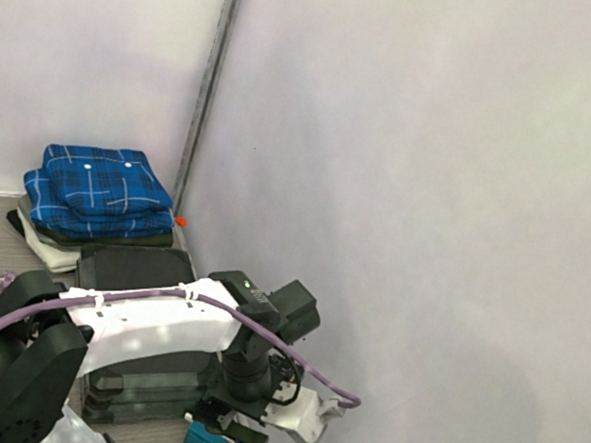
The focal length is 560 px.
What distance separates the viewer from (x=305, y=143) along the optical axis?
0.865 meters

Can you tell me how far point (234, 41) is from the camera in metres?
1.146

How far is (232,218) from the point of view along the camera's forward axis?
3.628 feet

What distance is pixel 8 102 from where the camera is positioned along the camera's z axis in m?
1.097

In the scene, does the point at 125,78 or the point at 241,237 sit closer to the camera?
the point at 241,237

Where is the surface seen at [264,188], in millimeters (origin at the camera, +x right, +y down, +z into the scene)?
(-56, -58, 985)

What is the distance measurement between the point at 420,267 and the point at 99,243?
2.128 feet

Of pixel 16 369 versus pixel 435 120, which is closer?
pixel 16 369

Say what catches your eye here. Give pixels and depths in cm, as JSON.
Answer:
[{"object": "white folded cloth", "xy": [50, 254], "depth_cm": 102.0}, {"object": "blue plaid folded shirt", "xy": [154, 223], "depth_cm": 108.6}]

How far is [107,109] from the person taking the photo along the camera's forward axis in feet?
3.900

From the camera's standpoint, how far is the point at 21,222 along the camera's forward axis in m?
1.101

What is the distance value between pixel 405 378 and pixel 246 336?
0.194m

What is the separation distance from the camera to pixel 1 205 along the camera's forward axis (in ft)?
3.773

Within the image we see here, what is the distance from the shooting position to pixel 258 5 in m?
1.047

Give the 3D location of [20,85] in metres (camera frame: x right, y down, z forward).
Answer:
(-0.559, -0.277, 1.086)

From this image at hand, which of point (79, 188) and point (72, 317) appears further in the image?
point (79, 188)

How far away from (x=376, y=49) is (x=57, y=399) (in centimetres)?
54.9

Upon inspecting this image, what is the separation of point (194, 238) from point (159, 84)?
0.362 meters
